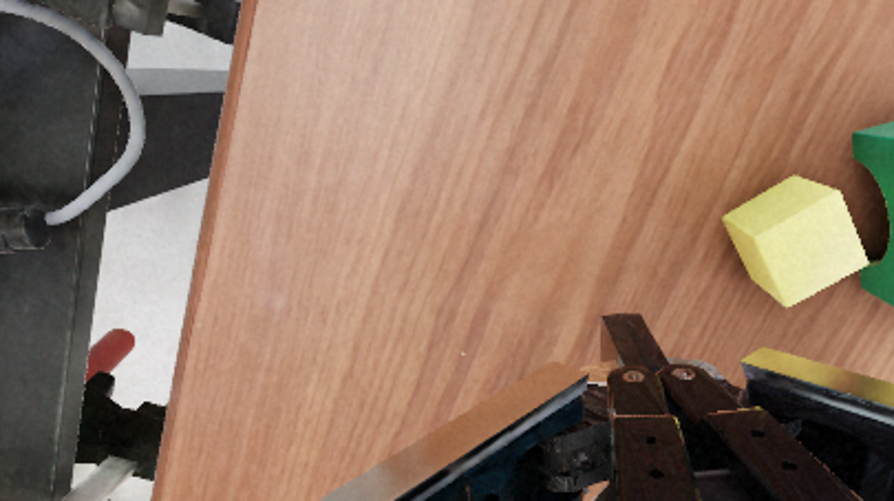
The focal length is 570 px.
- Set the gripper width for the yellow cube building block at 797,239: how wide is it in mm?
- 37 mm
